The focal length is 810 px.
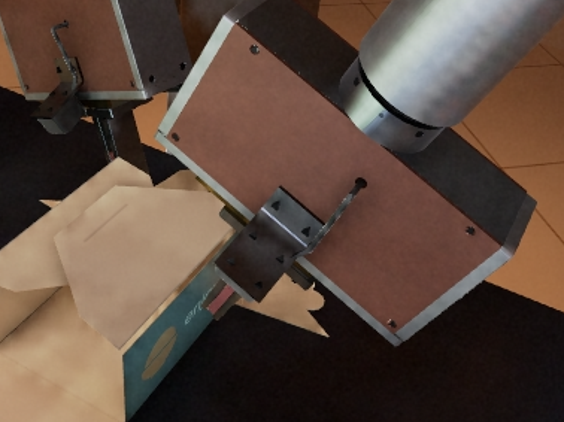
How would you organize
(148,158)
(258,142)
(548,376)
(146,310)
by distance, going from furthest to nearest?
(148,158), (548,376), (146,310), (258,142)

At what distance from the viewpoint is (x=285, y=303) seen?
0.550 meters

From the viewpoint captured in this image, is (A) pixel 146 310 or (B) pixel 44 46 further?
(B) pixel 44 46

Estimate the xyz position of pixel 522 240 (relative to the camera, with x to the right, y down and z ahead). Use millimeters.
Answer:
(639, 78, 2208)

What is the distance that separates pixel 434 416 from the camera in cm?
49.5

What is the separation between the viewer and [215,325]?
530mm

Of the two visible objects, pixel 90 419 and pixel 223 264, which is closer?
pixel 223 264

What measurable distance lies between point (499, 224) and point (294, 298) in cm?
23.9

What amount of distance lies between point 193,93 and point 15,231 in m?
0.274

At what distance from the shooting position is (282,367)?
0.510 m

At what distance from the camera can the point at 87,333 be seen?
510 millimetres

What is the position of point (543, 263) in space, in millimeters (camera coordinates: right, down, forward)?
(673, 133, 2147)

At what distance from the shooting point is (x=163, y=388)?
0.487 metres

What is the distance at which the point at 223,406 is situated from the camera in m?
0.483

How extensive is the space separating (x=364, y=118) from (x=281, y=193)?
59 millimetres

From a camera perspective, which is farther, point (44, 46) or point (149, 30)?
point (44, 46)

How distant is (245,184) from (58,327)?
204 mm

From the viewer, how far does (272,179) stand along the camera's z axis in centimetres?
36.5

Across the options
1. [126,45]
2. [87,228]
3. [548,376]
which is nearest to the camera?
[87,228]

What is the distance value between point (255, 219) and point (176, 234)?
0.113 metres

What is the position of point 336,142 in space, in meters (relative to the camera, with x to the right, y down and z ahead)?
(0.022, -0.029, 0.337)

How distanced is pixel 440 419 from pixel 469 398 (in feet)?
0.086

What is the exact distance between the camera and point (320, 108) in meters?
0.332
